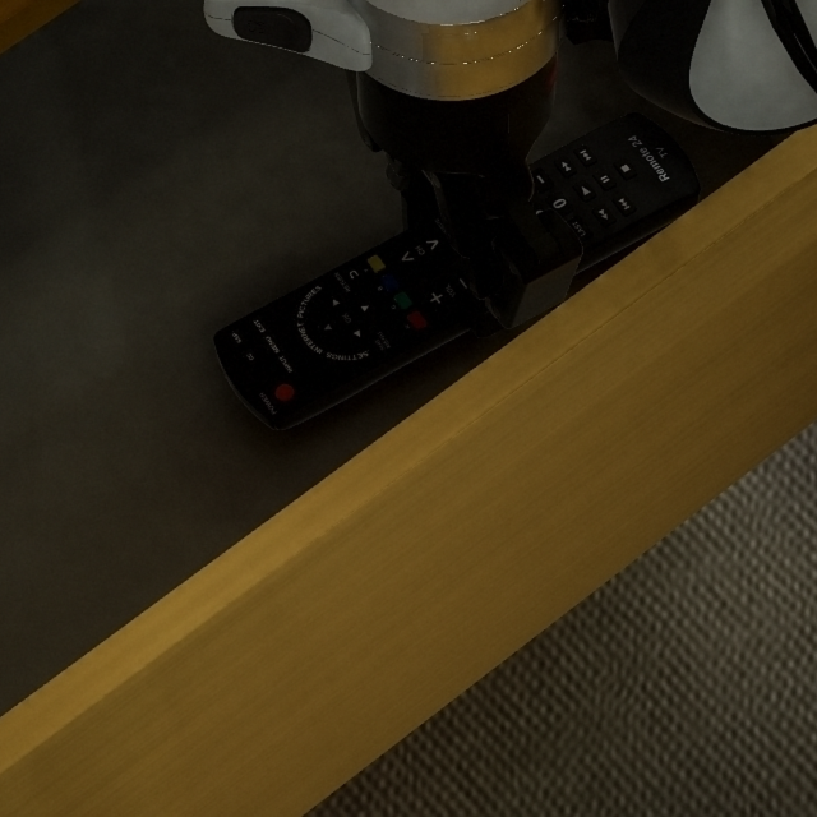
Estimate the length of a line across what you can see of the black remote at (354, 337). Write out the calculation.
Actual size ≈ 5.1 cm
Edge pixels: (321, 274), (377, 380)
Size in pixels = √((377 − 321)² + (380 − 274)²) = 120 px
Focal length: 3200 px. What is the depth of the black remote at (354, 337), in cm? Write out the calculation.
Distance from the camera = focal length × actual size ÷ size in pixels = 3200 × 5.1 ÷ 120 = 136.0 cm
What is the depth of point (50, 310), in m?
1.357
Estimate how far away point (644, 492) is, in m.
1.264
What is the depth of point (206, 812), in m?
1.196
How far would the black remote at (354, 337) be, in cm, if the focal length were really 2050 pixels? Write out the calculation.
Distance from the camera = focal length × actual size ÷ size in pixels = 2050 × 5.1 ÷ 120 = 87.1 cm
